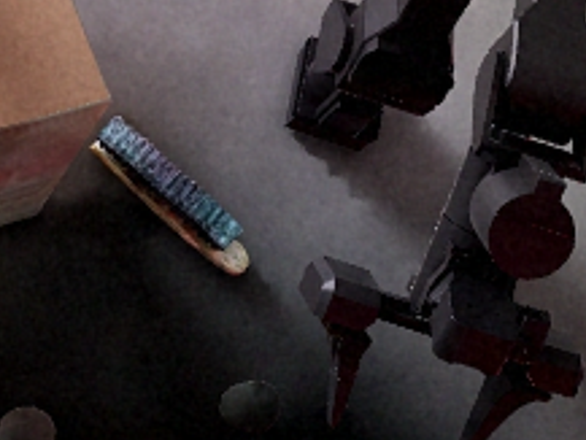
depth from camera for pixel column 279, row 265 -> 15.3ft.
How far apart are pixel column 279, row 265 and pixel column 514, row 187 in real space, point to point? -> 1.7ft.
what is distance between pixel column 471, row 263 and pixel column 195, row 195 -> 1.4ft.
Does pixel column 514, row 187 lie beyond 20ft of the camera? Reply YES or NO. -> NO.
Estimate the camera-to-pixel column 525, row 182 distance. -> 13.8ft.
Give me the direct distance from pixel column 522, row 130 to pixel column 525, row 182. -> 0.2ft.
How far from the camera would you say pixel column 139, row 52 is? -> 15.4ft.
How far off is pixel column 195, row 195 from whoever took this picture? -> 15.2ft.
